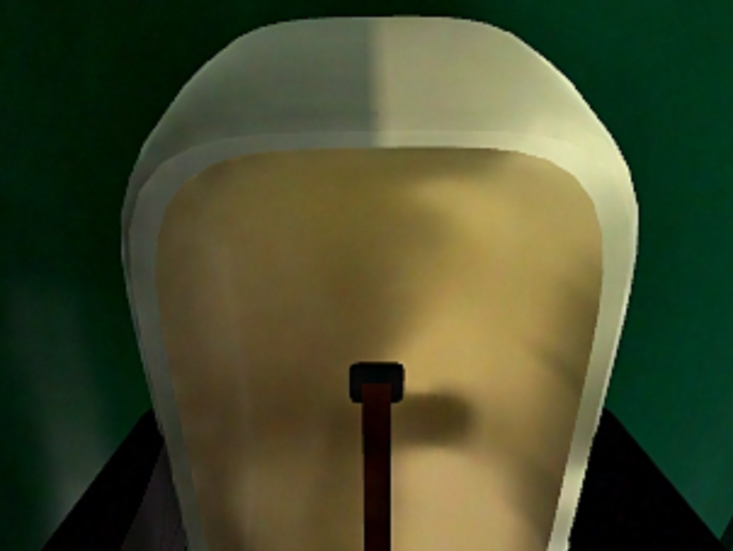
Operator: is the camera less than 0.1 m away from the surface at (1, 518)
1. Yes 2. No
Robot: 2. No
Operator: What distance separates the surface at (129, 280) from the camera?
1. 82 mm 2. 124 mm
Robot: 1. 82 mm
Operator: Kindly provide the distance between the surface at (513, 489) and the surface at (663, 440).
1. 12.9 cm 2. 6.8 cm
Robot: 2. 6.8 cm
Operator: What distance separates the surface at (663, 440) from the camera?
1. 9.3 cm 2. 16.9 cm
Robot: 2. 16.9 cm
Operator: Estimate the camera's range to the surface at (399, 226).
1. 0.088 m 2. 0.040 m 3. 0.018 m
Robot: 1. 0.088 m
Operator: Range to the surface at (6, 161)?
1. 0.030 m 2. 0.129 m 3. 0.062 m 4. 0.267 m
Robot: 2. 0.129 m
